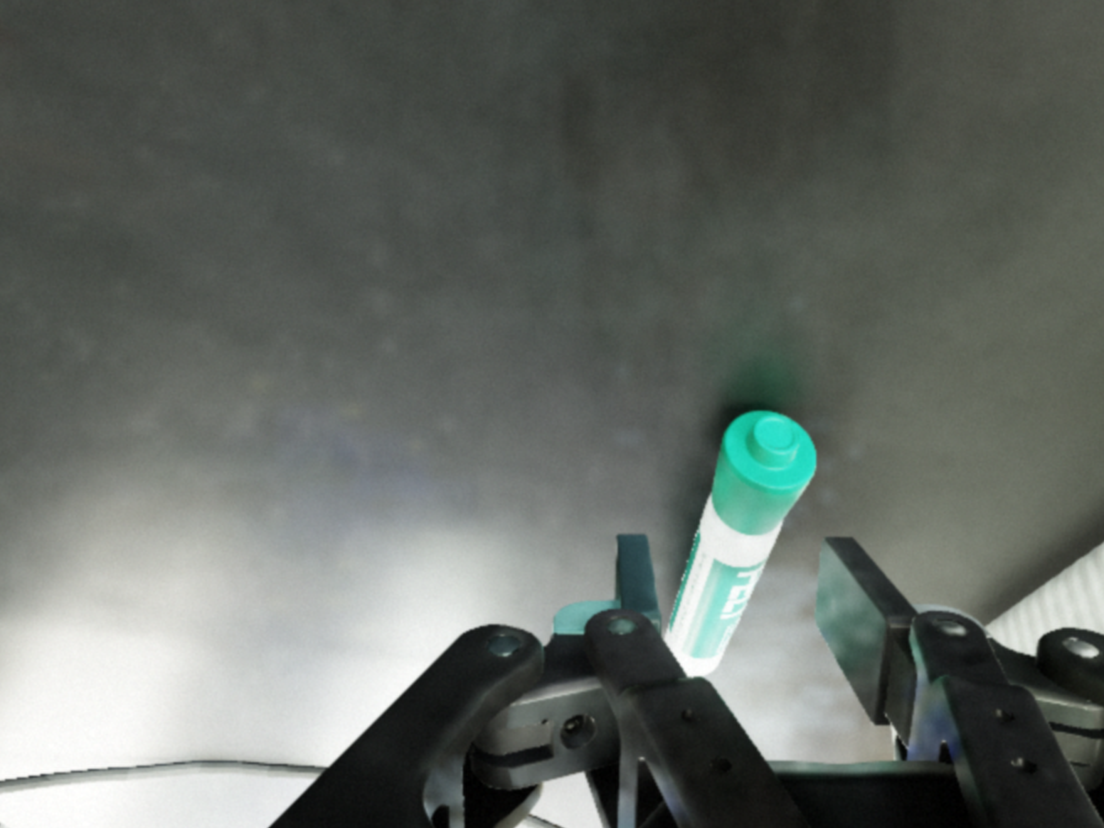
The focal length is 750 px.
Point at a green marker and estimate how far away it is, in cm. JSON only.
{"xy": [705, 579], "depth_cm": 18.3}
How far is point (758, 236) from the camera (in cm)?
11.9
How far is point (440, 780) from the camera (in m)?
0.09
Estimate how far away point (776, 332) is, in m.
0.14
